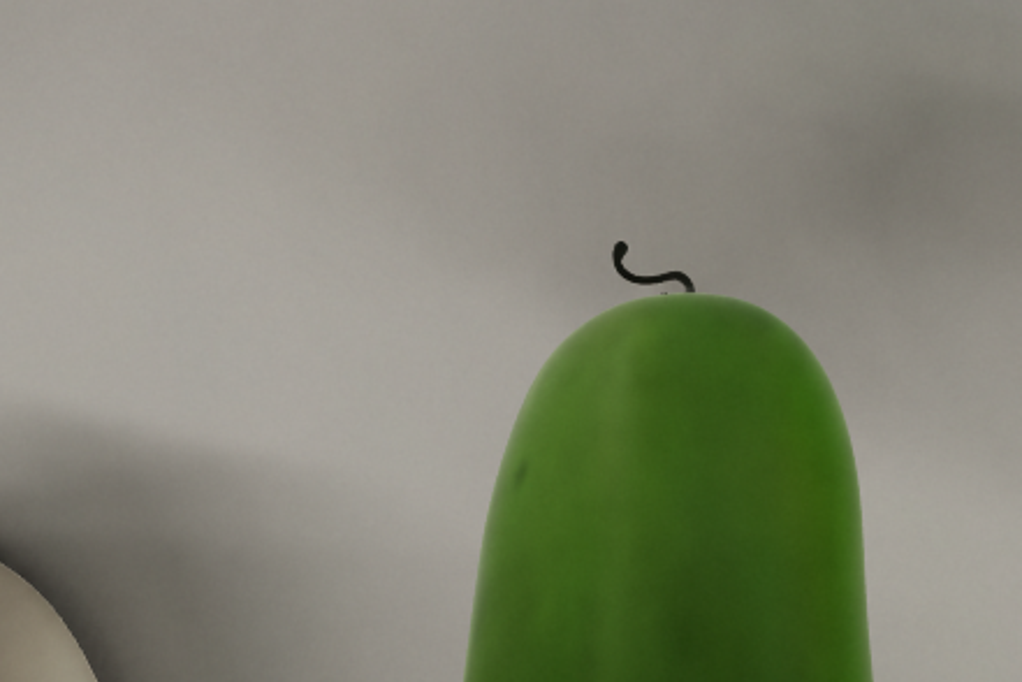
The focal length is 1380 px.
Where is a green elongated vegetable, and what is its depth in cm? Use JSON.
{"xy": [712, 462], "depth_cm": 16.0}
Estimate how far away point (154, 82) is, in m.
0.30
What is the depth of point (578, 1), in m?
0.32
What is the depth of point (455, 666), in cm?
35.3
